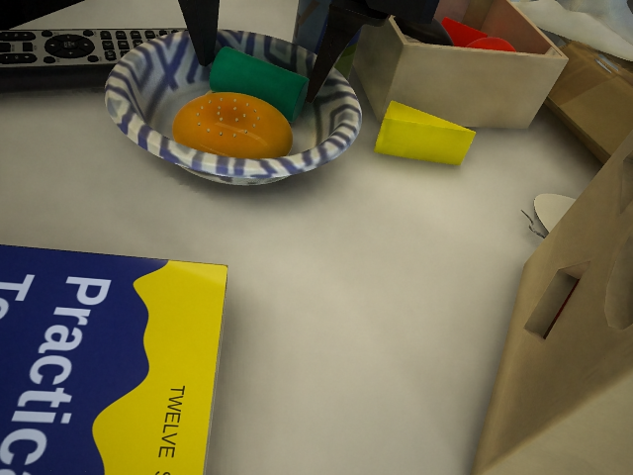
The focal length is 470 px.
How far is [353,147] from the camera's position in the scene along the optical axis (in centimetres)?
32.9

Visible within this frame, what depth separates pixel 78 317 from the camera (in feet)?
0.54

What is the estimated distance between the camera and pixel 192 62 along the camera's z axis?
1.056ft

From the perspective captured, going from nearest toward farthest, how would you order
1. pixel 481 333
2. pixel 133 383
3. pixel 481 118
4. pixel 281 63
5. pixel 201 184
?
pixel 133 383 < pixel 481 333 < pixel 201 184 < pixel 281 63 < pixel 481 118

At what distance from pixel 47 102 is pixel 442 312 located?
275 mm

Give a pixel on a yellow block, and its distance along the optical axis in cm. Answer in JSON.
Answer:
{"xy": [429, 132], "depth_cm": 31.6}

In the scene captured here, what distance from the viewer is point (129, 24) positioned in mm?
387

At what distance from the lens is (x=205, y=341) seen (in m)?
0.17

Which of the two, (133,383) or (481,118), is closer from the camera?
(133,383)

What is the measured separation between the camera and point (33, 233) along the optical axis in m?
0.24

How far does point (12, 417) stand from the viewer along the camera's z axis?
141mm

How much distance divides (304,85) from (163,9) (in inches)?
7.60

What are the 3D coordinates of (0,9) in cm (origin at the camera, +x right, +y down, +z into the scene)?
(-31.0, -22.4, 46.5)

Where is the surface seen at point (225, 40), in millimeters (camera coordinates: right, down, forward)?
(-63, -136, 327)

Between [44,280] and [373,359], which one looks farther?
[373,359]

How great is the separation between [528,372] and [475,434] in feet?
0.13

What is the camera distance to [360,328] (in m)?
0.23

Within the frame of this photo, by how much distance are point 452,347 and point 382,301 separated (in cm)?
4.1
